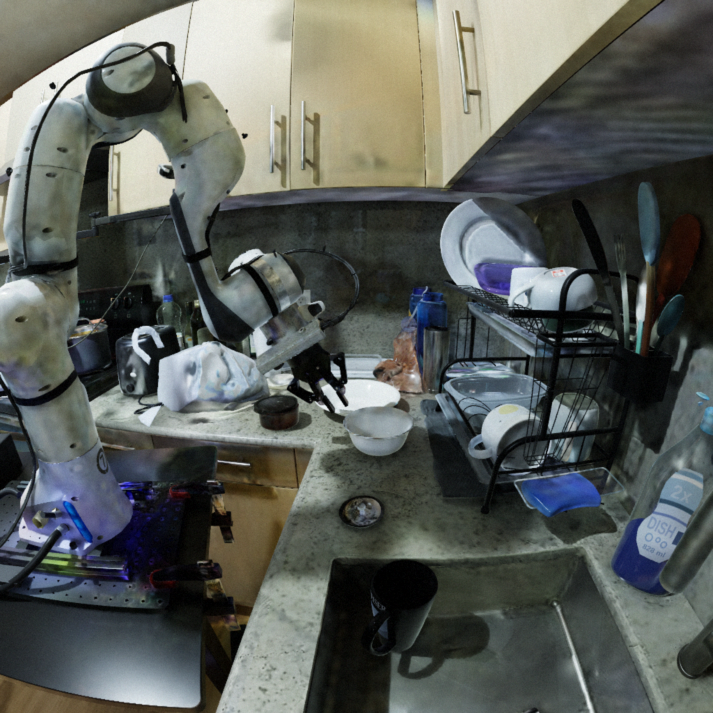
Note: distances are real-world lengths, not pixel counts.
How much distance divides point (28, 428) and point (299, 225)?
1093 mm

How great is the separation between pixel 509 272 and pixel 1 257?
1.277m

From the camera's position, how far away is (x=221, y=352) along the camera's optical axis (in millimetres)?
930

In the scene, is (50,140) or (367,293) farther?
(367,293)

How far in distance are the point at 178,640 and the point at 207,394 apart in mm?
623

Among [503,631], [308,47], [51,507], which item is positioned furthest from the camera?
[308,47]

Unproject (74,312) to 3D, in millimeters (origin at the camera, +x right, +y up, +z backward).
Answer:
(-403, 62, -420)

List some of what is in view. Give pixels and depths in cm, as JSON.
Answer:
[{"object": "white bowl", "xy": [378, 440], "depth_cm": 69.1}, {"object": "dish rack", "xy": [649, 373], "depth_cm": 38.9}, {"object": "cabinet door", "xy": [346, 116], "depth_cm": 86.4}, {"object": "white plastic bag", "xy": [186, 379], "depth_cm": 89.1}, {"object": "dark round container", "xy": [289, 416], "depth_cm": 84.0}]

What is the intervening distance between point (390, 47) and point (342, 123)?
0.286 meters

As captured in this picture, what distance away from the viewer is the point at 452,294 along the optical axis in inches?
50.29

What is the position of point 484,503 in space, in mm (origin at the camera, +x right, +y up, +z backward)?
(211, -241, -549)

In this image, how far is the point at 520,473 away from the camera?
54.4 cm

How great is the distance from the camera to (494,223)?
822 mm

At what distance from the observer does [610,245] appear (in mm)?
581

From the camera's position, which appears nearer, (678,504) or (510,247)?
(678,504)

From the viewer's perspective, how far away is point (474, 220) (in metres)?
0.812

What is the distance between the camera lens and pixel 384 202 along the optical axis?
3.968 feet

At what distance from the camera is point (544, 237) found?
2.956 ft
